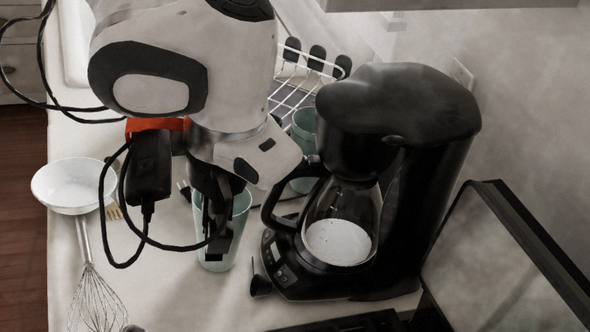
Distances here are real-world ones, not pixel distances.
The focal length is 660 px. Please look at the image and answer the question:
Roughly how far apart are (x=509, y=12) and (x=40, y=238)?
6.054 feet

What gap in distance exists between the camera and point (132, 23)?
1.969 ft

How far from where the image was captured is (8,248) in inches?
87.50

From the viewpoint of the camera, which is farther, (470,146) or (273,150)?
(470,146)

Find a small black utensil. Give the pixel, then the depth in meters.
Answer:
(265, 286), 0.985 meters

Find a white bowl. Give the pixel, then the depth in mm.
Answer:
(59, 192), 1120 mm

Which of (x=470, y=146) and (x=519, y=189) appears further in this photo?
(x=519, y=189)

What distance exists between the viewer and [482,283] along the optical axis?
2.619 ft

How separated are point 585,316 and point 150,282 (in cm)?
60.8

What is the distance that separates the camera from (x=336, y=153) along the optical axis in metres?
0.88

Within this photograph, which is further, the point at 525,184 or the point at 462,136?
the point at 525,184

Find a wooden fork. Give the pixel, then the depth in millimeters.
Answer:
[112, 206], 1114 millimeters

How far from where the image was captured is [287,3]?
5.860ft

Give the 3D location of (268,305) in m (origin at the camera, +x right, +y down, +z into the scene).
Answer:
(-0.039, 0.208, 0.989)

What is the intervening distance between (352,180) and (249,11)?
0.38m

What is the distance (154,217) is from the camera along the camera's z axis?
1.11 meters

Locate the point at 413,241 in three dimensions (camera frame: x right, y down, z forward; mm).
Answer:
(173, 111, 967)

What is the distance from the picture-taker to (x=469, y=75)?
103.7 centimetres

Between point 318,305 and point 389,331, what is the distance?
11.3 cm

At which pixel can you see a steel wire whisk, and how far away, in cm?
[83, 233], 102.8 cm

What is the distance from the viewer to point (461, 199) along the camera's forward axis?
0.84 m
